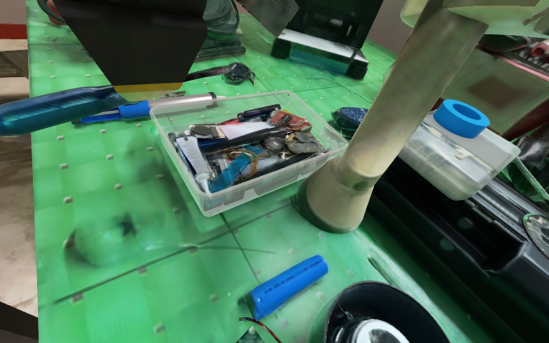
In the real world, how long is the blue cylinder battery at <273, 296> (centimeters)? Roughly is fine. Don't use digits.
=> eight centimetres
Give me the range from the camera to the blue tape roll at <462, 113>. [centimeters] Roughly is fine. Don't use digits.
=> twenty-seven centimetres
